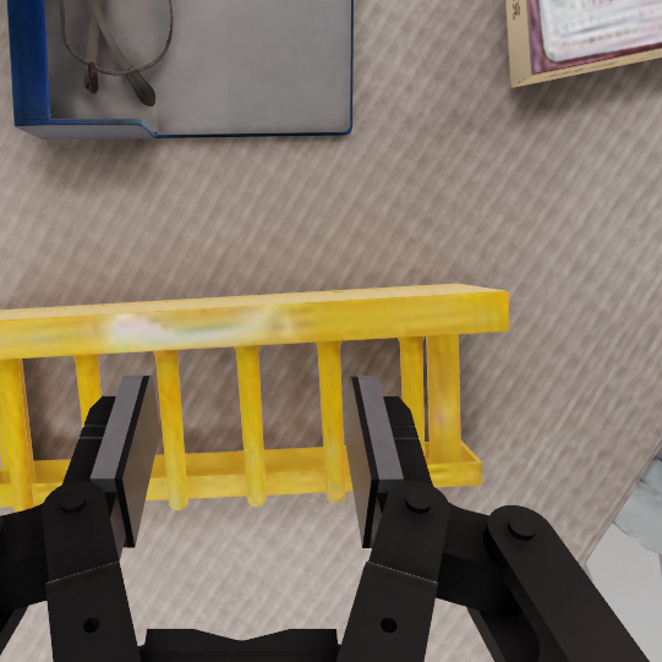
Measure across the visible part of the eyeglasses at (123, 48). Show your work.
Physical size ~ 4.3 cm
Edges: (67, 48), (168, 48)
Size in the image = 168 - 67 = 101 px
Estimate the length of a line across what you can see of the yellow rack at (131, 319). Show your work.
Physical size ~ 8.7 cm
Edges: (207, 297), (218, 497)
Size in the image = sqrt((218 - 207)**2 + (497 - 297)**2) = 200 px
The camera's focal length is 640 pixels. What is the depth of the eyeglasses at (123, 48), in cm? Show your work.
Distance = focal length * physical size / size in the image = 640 * 4.3 / 101 = 27.2 cm
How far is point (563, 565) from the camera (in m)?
0.113
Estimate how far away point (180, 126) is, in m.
0.285
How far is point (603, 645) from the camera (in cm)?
10.1
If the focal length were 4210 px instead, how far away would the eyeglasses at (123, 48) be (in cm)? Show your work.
Distance = focal length * physical size / size in the image = 4210 * 4.3 / 101 = 179.2 cm
